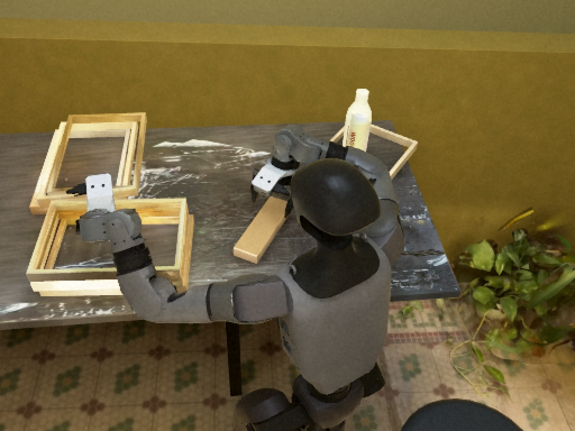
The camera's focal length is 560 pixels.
Let me know the depth of the cream tall bottle at x=359, y=118. Use cm.
Answer:
137 cm.
Length of the straight line joining the cream tall bottle at x=359, y=118 and the spot at x=191, y=247 in cm?
Answer:
51 cm.
How far from the camera would you say the light brown rectangular block at x=276, y=209 is in cm?
Answer:
136 cm.
